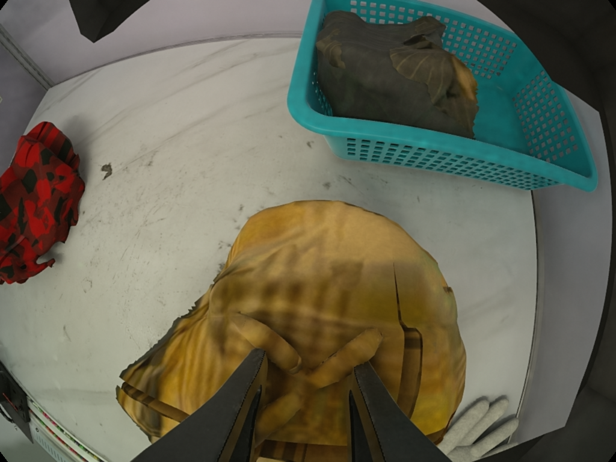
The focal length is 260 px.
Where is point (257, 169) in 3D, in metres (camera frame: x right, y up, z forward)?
(-0.057, 0.068, 0.283)

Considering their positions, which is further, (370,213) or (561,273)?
(561,273)

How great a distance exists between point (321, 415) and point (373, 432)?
46 millimetres

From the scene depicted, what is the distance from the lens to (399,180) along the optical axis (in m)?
0.272

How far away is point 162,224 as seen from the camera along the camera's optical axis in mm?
273

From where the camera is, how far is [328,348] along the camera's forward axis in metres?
0.100

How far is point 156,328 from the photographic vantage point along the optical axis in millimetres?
242

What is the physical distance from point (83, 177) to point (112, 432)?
0.383m

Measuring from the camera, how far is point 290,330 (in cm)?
10.6

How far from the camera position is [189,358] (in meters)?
0.115

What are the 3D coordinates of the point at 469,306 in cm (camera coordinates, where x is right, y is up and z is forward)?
(17.1, -8.0, 23.3)

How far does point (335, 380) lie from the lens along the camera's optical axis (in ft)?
0.282

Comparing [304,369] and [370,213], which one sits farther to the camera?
[370,213]

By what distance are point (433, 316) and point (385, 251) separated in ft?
0.131

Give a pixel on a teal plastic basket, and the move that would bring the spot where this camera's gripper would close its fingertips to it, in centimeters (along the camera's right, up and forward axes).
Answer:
[473, 159], offset (15.6, 12.0, 11.1)

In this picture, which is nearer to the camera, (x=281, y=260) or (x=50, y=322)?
(x=281, y=260)

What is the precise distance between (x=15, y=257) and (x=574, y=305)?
2.496ft

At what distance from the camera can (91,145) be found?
31.8cm
